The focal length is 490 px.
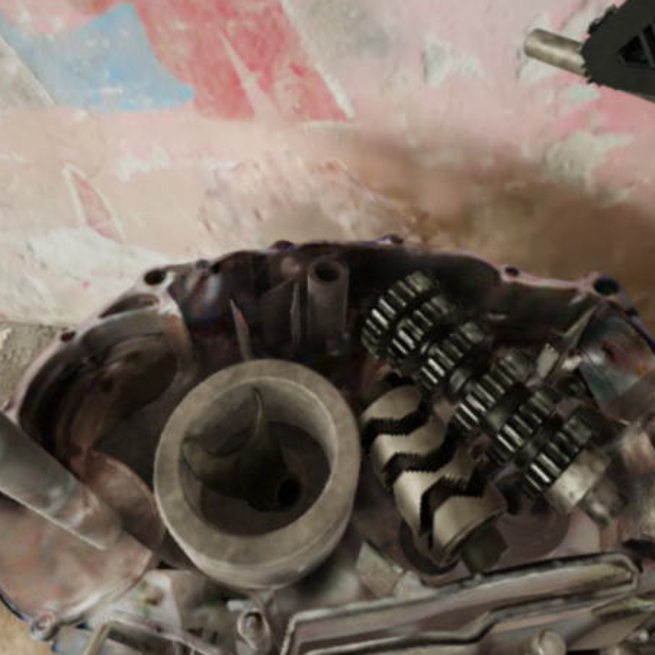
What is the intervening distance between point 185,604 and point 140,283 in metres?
0.129

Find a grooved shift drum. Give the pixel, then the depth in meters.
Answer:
[434,493], 0.206 meters

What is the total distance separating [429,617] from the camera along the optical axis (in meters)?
0.223

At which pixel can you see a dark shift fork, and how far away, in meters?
(231, 472), 0.225 meters

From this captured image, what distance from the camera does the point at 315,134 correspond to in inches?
13.79

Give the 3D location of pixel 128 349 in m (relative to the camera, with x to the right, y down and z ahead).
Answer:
(-0.087, 0.002, 0.233)

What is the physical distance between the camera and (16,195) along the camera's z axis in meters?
0.459

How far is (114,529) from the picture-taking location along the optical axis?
0.699 feet

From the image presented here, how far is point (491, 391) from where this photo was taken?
0.213 meters

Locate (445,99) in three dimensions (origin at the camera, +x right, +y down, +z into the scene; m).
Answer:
(0.083, -0.164, 0.311)

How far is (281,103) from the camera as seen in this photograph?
1.096 ft

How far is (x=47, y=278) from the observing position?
56.0 centimetres

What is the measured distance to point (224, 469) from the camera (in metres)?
0.222

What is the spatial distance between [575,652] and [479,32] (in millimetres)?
300
